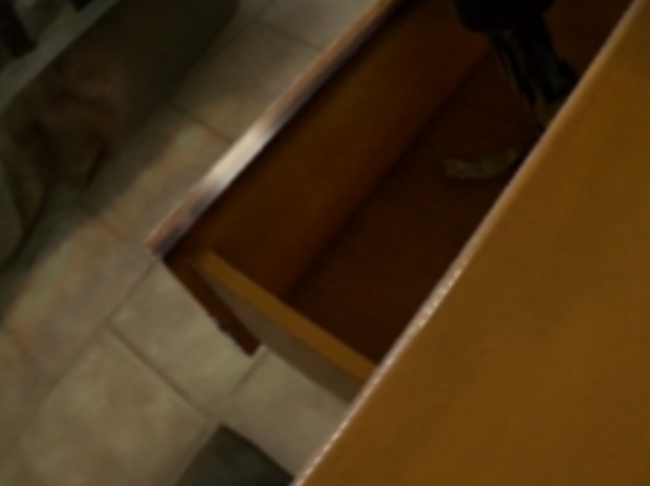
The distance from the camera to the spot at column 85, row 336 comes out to 128.8 cm.
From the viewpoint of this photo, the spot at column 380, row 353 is 46.2 cm away.
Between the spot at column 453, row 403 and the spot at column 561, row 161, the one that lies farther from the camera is the spot at column 561, row 161.
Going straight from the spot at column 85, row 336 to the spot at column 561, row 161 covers 122.6 cm.
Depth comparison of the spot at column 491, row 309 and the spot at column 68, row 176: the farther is the spot at column 68, row 176.
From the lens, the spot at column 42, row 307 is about 134.6 cm away.
